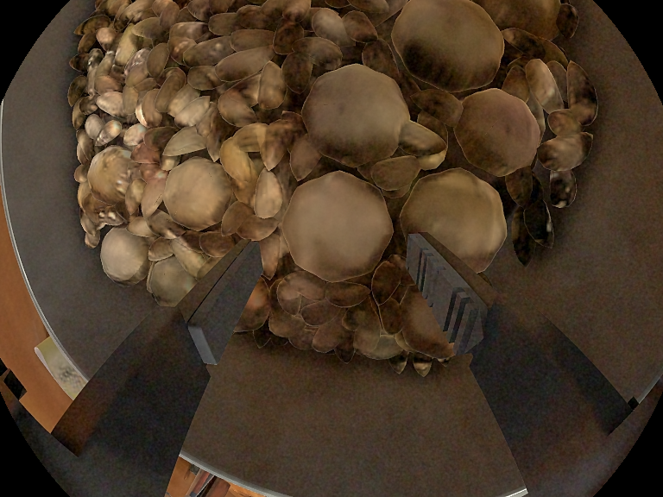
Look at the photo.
To line the gripper up with the surface at (82, 271), it needs to move 19.2 cm left.
For a straight-on approach to the surface at (450, 99), shift the end effector 4.3 cm right and 5.5 cm up.
The TCP reaches the surface at (336, 213) after a tool-frame translation of 0.1 cm right, 1.0 cm up and 1.5 cm forward.
The fingertips would draw even with the surface at (450, 99) after a forward move of 1.3 cm.
The TCP, moving up or down in the tool frame to center on the surface at (82, 271), needs to go 3.0 cm down.
